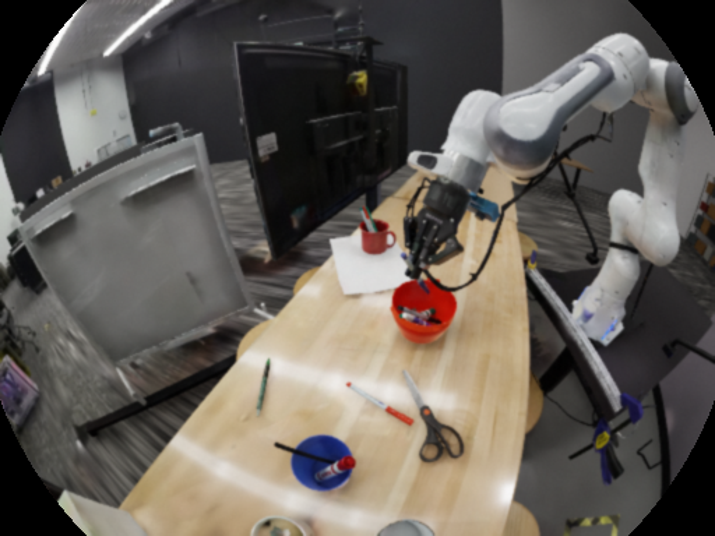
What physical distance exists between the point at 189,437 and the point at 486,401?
56.6 centimetres

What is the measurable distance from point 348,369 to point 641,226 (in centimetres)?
70.7

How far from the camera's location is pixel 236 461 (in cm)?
32.9

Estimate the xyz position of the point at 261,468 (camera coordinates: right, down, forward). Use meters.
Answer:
(-0.158, 0.331, 0.325)

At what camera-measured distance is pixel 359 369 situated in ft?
1.606

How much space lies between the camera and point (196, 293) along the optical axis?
4.471 feet

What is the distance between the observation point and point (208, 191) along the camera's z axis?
1.136 metres

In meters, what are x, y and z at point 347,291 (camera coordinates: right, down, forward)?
(-0.026, 0.058, 0.660)

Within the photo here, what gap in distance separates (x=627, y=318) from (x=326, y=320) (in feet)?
3.174

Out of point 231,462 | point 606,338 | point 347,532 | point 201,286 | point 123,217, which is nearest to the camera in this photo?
point 347,532

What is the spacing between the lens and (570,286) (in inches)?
27.35

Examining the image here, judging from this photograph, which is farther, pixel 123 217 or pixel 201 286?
pixel 201 286

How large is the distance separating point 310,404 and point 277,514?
0.705 feet

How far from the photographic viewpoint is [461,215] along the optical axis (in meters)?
0.397

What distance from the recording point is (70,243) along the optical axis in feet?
2.482

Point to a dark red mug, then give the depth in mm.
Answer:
(379, 239), 761 mm

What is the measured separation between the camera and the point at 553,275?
2.451 feet

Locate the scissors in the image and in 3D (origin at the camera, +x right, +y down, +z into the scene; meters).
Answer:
(433,438), at (0.124, 0.280, 0.354)

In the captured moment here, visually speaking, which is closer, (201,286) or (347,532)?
(347,532)
